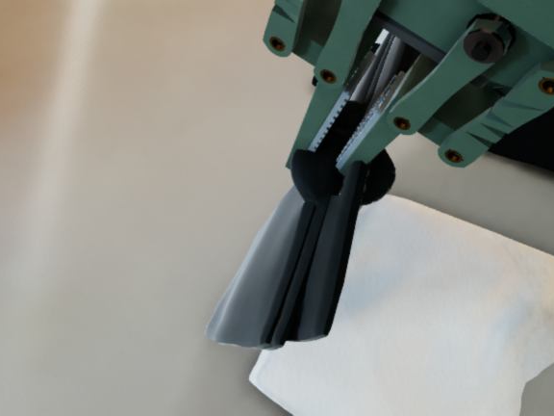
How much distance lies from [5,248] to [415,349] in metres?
0.29

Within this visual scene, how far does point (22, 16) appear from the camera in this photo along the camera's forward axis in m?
0.56

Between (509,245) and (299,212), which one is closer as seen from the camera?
(299,212)

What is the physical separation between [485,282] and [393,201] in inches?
3.07

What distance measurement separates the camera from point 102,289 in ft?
1.33

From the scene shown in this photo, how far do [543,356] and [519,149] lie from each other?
14.7 cm

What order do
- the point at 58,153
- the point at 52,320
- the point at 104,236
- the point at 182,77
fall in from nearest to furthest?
the point at 52,320 → the point at 104,236 → the point at 58,153 → the point at 182,77

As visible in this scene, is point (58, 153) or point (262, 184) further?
point (58, 153)

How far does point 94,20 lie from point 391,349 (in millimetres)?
396

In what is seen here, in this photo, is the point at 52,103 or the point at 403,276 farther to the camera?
the point at 52,103

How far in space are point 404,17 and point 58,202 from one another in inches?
13.50

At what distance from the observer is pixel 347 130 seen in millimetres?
260

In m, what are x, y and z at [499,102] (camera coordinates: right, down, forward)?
(0.063, -0.030, 0.175)

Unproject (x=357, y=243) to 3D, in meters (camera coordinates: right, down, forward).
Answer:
(0.052, 0.023, 0.395)

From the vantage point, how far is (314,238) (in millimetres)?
246

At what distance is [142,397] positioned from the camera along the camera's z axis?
0.36 meters

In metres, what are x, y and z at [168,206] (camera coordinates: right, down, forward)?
(-0.078, -0.001, 0.437)

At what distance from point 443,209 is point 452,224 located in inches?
0.85

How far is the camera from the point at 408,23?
0.567 feet

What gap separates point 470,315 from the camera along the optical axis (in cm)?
36.4

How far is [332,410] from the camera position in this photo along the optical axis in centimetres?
33.9

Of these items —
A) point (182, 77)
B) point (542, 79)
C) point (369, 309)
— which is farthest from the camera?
point (182, 77)

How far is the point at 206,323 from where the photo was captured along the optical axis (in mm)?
387
